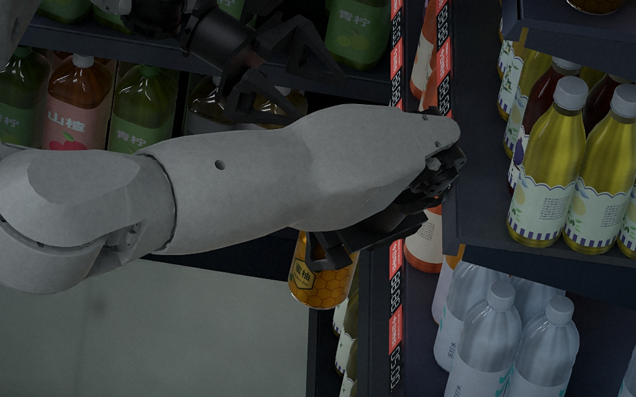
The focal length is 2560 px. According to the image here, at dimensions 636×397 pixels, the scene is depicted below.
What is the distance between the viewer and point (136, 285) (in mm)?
4099

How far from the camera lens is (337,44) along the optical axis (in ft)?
12.712

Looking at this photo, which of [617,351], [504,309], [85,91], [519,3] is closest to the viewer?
[519,3]

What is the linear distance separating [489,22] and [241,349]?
3.777 feet

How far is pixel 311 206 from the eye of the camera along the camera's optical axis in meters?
2.347

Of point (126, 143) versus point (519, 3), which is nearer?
point (519, 3)

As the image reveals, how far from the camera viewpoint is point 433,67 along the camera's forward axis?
3.244 meters

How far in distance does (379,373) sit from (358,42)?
0.654 m

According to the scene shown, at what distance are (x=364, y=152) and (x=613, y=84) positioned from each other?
0.424 metres

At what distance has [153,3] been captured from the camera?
2.724 m

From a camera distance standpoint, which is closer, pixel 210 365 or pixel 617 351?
pixel 617 351

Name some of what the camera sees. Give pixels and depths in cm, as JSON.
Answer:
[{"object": "water bottle", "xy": [484, 343], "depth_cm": 285.5}, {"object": "yellow tea bottle", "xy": [552, 172], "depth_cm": 266.6}]

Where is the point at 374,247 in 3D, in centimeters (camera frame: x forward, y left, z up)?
(256.4, -5.7, -4.9)

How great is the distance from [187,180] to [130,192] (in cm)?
6.7

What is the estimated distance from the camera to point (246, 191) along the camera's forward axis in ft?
7.494

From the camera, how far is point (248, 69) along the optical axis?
104.91 inches

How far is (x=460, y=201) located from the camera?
109.41 inches

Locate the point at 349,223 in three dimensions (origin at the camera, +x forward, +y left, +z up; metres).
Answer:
(2.423, -0.030, -0.023)
